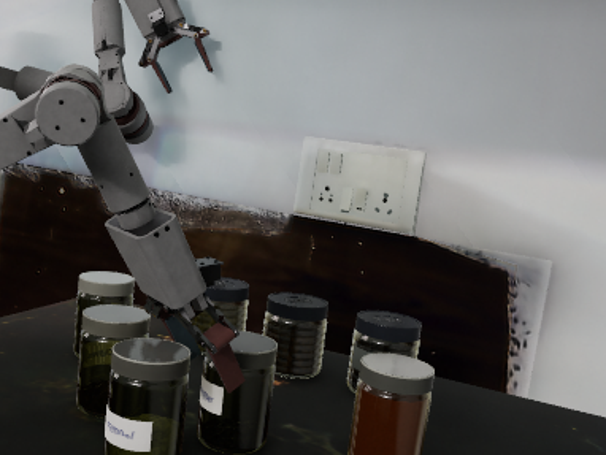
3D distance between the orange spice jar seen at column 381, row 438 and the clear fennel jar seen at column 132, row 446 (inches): 10
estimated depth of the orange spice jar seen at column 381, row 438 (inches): 27
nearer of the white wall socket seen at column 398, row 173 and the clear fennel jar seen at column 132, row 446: clear fennel jar
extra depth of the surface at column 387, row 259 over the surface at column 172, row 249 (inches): 25
